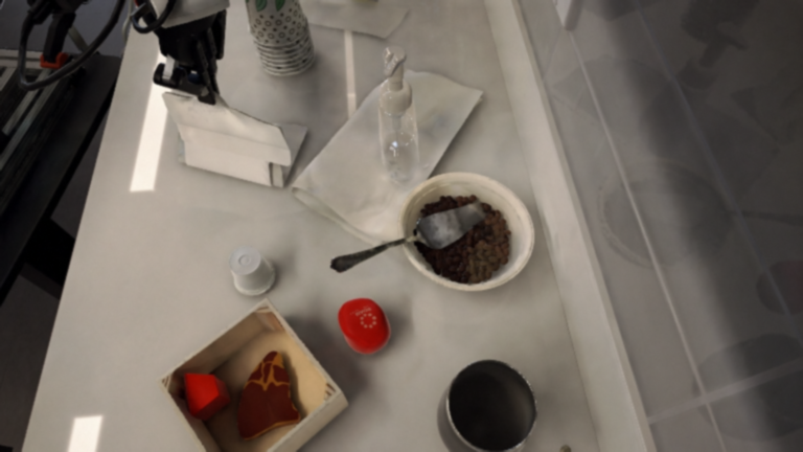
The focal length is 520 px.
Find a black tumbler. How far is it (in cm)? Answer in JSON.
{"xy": [495, 415], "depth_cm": 54.4}
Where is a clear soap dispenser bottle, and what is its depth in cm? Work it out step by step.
Position in the image: (394, 130)
Endpoints: (379, 139), (418, 137)
Size in the image = sqrt((418 - 379)**2 + (139 - 137)**2) = 39 px
Actual size ~ 4.9 cm
Depth = focal length * actual size / size in the image = 520 * 4.9 / 39 = 65.3 cm
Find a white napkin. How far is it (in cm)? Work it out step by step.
Position in the image: (271, 160)
Endpoints: (171, 116), (292, 163)
Size in the image = sqrt((292 - 171)**2 + (163 - 116)**2) = 130 px
Actual size ~ 17.4 cm
Depth = focal length * actual size / size in the image = 520 * 17.4 / 130 = 69.6 cm
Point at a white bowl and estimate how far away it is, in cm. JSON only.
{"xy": [407, 211], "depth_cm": 61.6}
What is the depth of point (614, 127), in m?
0.460
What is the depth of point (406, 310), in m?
0.609
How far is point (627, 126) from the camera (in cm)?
43.5
